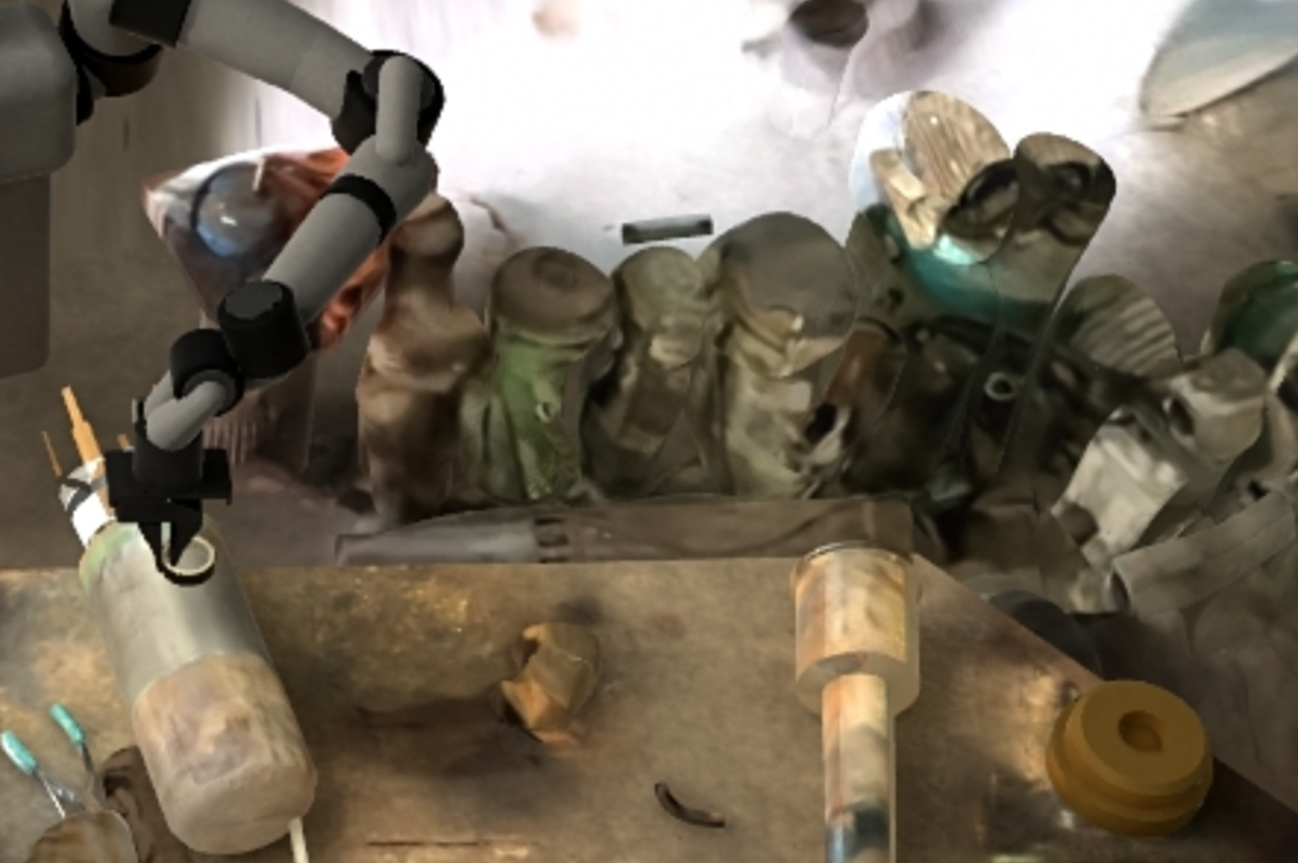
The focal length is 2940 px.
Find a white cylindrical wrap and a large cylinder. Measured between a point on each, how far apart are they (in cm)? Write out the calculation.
White cylindrical wrap: pixel (74, 497), depth ≈ 267.7 cm
Large cylinder: pixel (218, 682), depth ≈ 250.7 cm
Gap across the image ≈ 21.9 cm
Depth gap = 267.7 - 250.7 = 17.0 cm
Distance = √(gap across the image² + depth gap²) = √(21.9² + 17.0²) = 27.7 cm
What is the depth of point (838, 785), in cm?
260.0
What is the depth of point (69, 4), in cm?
258.7
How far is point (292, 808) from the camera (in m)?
2.51
